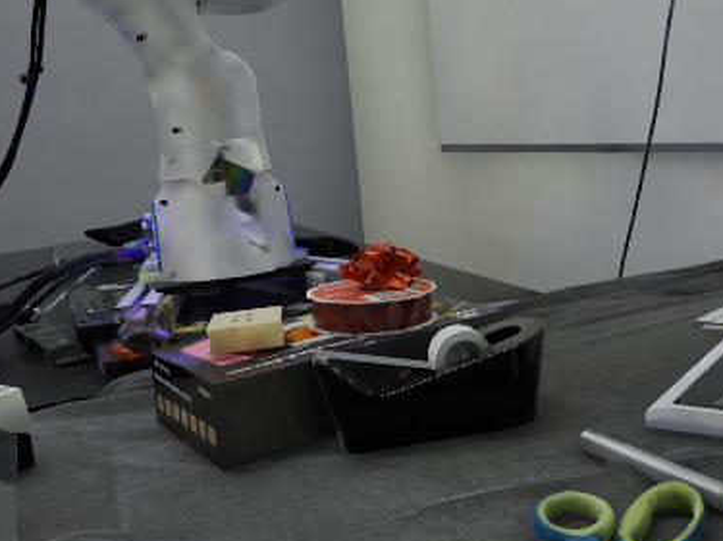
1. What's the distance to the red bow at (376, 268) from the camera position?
The red bow at (376, 268) is at a depth of 67.1 cm.
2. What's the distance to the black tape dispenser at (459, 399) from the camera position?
The black tape dispenser at (459, 399) is at a depth of 57.7 cm.
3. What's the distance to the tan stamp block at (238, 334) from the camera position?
The tan stamp block at (238, 334) is at a depth of 62.4 cm.
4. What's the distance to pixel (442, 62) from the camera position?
Pixel (442, 62) is at a depth of 202.9 cm.
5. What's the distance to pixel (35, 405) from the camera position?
Pixel (35, 405) is at a depth of 77.6 cm.
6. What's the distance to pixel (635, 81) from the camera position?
Pixel (635, 81) is at a depth of 138.6 cm.
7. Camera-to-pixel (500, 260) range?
As far as I can tell, pixel (500, 260) is 191.9 cm from the camera.
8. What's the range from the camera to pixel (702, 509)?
Pixel (702, 509) sits 42.0 cm from the camera.
